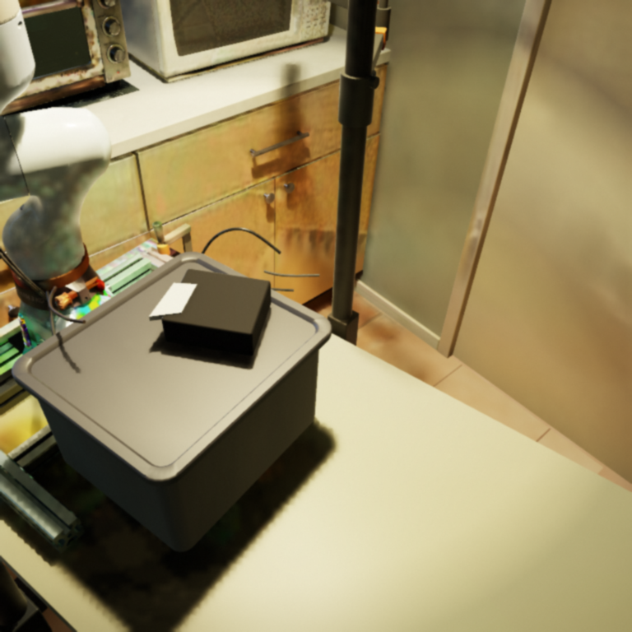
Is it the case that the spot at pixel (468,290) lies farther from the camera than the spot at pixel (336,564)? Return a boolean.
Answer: true
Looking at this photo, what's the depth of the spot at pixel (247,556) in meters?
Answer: The camera is 0.86 metres from the spot at pixel (247,556).
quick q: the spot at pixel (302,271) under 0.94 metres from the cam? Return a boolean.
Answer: false
